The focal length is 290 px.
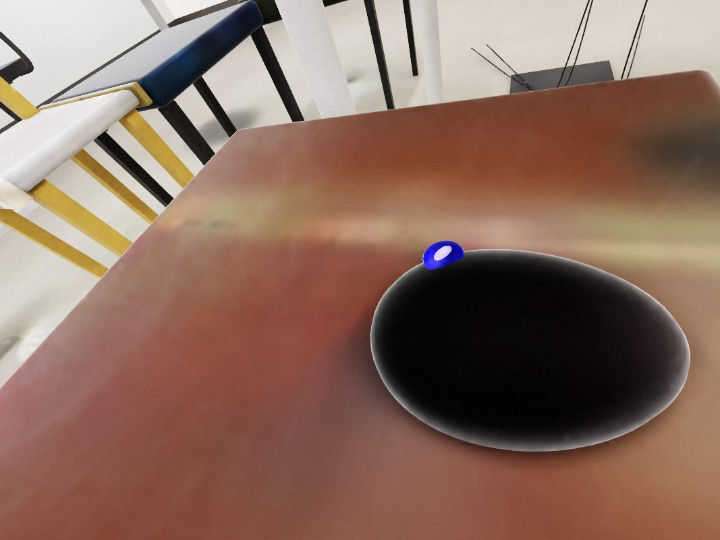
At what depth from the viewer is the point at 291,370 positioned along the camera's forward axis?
13.4cm

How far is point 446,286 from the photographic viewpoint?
0.325 feet

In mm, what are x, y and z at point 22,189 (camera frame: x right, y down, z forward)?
(-526, -127, 475)

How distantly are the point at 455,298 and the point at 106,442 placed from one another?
17.1 cm

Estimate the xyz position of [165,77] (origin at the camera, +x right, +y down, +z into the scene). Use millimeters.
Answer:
(-413, -411, 639)

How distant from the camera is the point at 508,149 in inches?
7.11

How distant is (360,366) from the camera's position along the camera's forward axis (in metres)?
0.126

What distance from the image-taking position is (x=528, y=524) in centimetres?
8.3

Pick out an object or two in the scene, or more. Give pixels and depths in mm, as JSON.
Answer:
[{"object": "yellow-framed chair", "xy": [43, 132], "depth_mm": 569}]

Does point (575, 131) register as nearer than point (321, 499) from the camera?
No

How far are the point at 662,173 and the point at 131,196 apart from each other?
1.149 metres

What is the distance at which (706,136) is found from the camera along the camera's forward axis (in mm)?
144

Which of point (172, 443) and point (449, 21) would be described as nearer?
point (172, 443)

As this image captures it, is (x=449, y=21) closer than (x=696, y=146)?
No

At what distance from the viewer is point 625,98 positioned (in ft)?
0.583

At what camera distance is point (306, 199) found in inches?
8.30

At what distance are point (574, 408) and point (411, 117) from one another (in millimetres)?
228

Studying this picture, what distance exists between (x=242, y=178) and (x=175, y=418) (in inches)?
7.48
